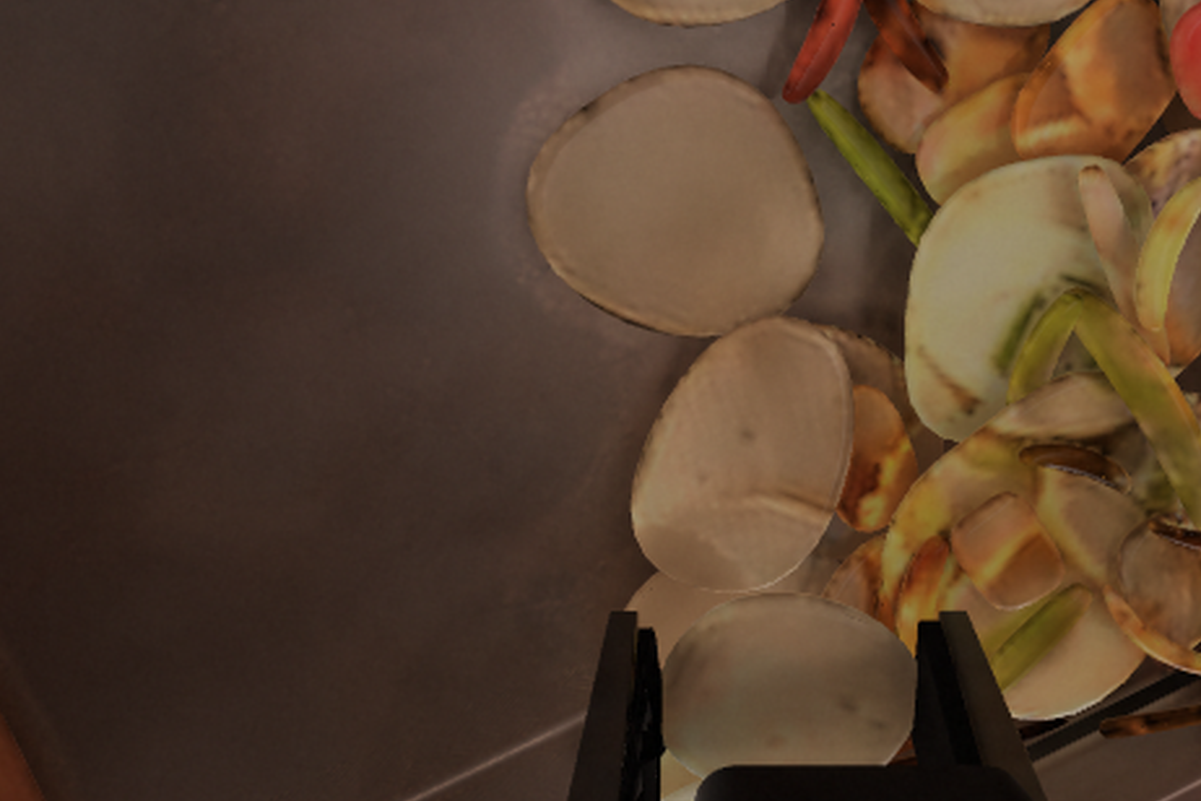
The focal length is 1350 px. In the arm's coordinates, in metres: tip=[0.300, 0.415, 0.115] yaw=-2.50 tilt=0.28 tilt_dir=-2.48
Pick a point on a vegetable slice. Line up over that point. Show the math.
Vegetable slice: pixel (710, 237)
Spot straight below the gripper: (700, 531)
Error right in the image ≈ 0.005 m
Error up in the image ≈ 0.048 m
Image right, in the arm's axes = (cos(yaw), sin(yaw)) = (cos(-2.50), sin(-2.50)) = (-0.801, -0.598)
Image up, in the arm's axes = (-sin(yaw), cos(yaw)) = (0.598, -0.801)
Move = error right × image right + error up × image up = 0.005 × (-0.801, -0.598) + 0.048 × (0.598, -0.801) = (0.025, -0.041) m
Goal = tip + move = (0.300, 0.415) + (0.025, -0.041) = (0.325, 0.374) m
Distance to move = √(0.025² + (-0.041)²) = 0.048 m
Lined up to begin with (within 0.02 m)? 0.048 ≥ 0.02, so no
